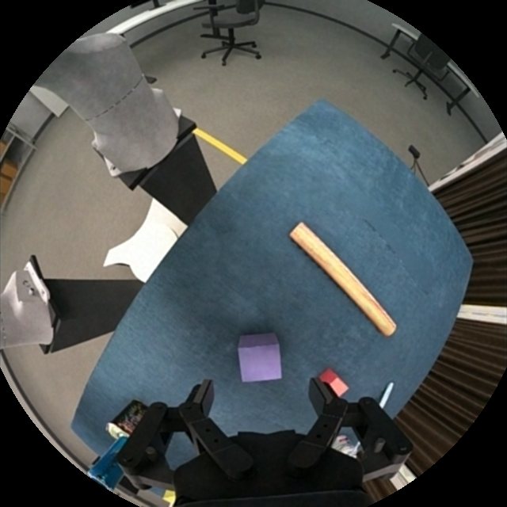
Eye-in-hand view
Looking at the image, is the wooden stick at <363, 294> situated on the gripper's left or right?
Right
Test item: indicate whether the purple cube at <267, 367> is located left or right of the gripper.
Right
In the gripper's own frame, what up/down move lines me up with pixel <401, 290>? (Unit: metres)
0.063 metres up
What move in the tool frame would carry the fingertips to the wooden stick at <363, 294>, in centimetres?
15.1 centimetres to the right, 6.7 centimetres up and 9.9 centimetres forward
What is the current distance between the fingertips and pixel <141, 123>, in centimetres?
35.6 centimetres
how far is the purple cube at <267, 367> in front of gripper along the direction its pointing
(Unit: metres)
0.074 metres
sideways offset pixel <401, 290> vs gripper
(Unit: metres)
0.258 metres to the right
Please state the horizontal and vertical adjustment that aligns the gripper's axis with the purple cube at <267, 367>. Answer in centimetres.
1.0 centimetres to the right and 1.9 centimetres down
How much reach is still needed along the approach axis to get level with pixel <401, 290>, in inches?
5.0 inches
